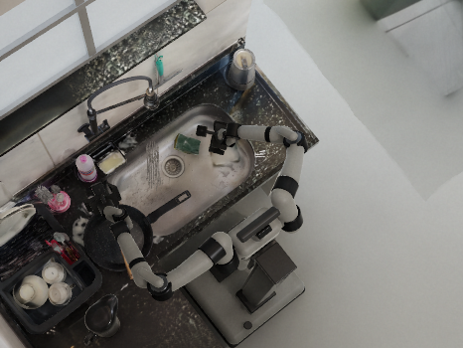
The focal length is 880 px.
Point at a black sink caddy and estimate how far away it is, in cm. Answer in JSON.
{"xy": [111, 148], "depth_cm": 362.3}
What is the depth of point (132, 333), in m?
3.503
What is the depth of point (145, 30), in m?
3.109
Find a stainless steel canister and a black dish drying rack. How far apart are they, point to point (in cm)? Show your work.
Stainless steel canister: pixel (240, 77), depth: about 362.1 cm
Black dish drying rack: pixel (93, 280), depth: about 351.0 cm
Difference across the image: about 101.7 cm
Depth difference = 362.1 - 351.0 = 11.1 cm
Straight-line distance = sqrt(difference across the image^2 + depth difference^2) = sqrt(101.7^2 + 11.1^2) = 102.3 cm
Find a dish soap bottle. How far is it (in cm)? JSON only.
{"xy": [86, 170], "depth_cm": 337.7}
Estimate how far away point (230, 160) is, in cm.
386.7
